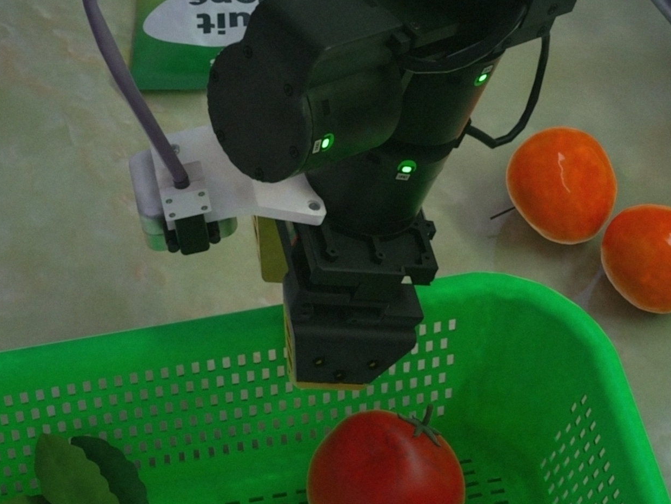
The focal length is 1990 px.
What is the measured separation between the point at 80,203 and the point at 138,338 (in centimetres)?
19.1

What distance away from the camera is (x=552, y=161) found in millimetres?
1037

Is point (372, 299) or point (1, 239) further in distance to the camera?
point (1, 239)

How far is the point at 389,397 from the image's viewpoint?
97.2 cm

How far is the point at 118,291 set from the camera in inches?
41.48

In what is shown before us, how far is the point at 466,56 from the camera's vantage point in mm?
764

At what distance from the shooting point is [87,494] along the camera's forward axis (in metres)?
0.908

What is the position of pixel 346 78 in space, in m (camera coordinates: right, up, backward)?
(0.004, 0.067, -0.767)

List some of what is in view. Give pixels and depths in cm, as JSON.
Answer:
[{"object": "orange fruit", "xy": [566, 165], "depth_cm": 103.7}, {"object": "green plastic basket", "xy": [550, 369], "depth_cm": 94.6}]

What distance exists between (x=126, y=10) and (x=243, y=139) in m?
0.410

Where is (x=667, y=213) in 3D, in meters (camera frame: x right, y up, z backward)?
(0.172, 0.020, -1.027)

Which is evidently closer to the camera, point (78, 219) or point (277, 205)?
point (277, 205)

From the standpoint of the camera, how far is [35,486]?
0.984 meters

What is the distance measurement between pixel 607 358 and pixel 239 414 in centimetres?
20.2

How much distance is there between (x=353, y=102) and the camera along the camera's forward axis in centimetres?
76.9

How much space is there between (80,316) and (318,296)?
225mm

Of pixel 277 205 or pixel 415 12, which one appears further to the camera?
pixel 277 205

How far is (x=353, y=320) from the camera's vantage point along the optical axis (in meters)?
0.879
